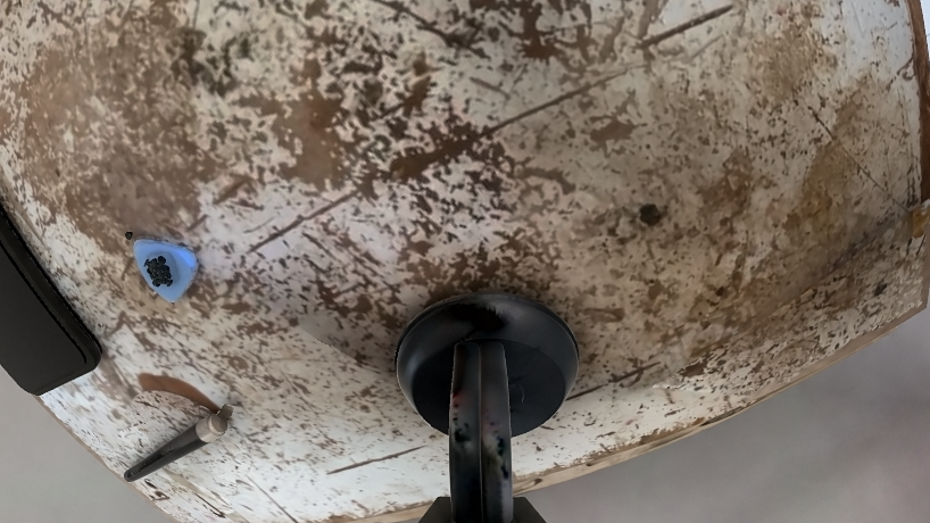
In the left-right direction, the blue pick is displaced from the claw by 9 cm to the left.
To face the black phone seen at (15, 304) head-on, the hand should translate 18 cm to the left and 4 cm up.
